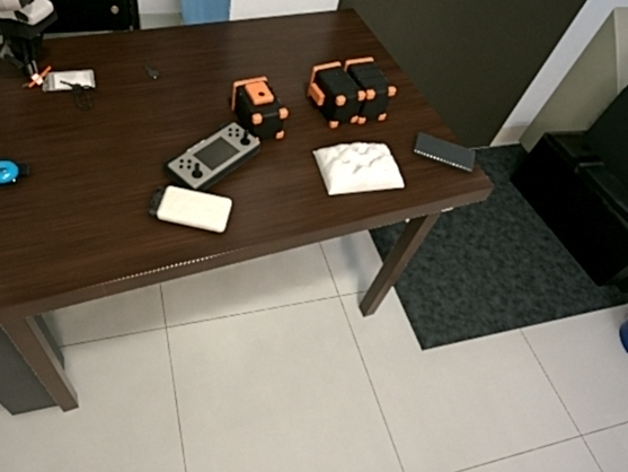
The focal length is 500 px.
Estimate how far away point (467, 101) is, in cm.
202.6
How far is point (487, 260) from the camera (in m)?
1.914
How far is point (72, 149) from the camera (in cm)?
105.0
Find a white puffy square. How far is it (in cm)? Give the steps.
Position in the image: (365, 164)
Opposite edges: (321, 170), (394, 163)
Span in the image = √((394 - 321)² + (170 - 163)²) = 73 px
Physical span ≈ 16.3 cm
Distance = focal length · physical span / span in the image = 500 · 16.3 / 73 = 111.6 cm
